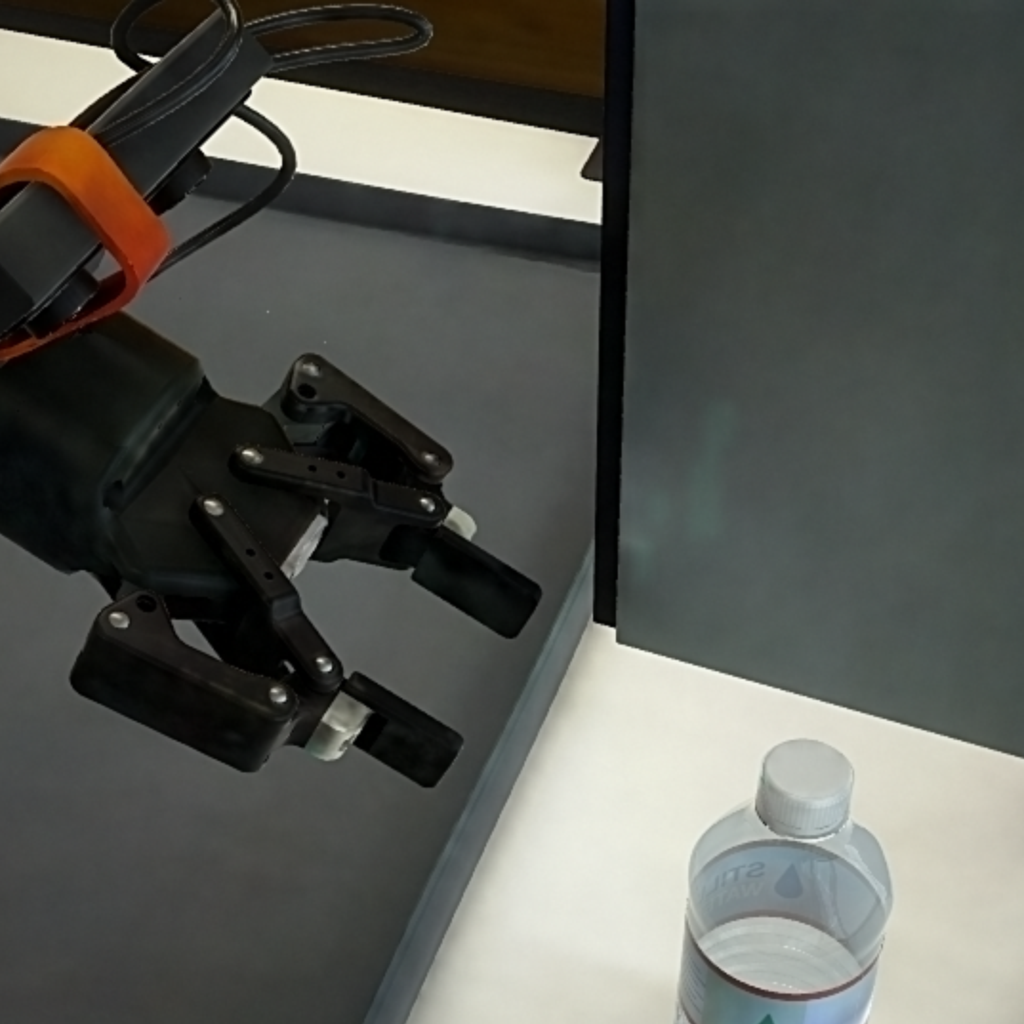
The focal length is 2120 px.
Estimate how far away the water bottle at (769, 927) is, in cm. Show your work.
True span ~ 6.0 cm
Endpoints: (684, 919), (884, 939)
Span in the image = sqrt((884 - 684)**2 + (939 - 919)**2) = 201 px
Distance from the camera = focal length * true span / span in the image = 2120 * 6.0 / 201 = 63.3 cm
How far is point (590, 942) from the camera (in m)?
0.809
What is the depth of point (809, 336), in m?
0.669
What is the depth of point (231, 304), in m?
1.129
